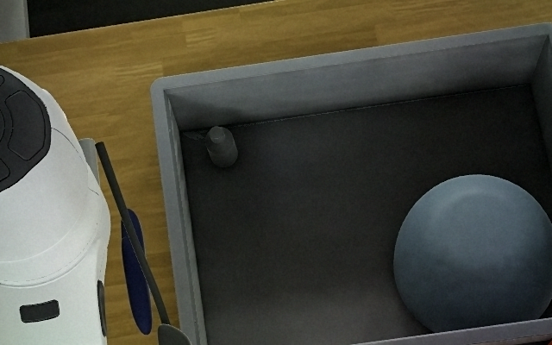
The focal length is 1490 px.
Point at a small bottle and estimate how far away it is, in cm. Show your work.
Position in the image: (218, 149)
Edge pixels: (207, 151), (234, 142)
Span in pixels = √((234 - 207)² + (151 - 142)²) = 28 px
True span ≈ 2.8 cm
Distance from the camera = focal length × true span / span in pixels = 1490 × 2.8 / 28 = 149.0 cm
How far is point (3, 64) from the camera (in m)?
1.569
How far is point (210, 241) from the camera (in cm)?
147.5
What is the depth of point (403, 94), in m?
1.502
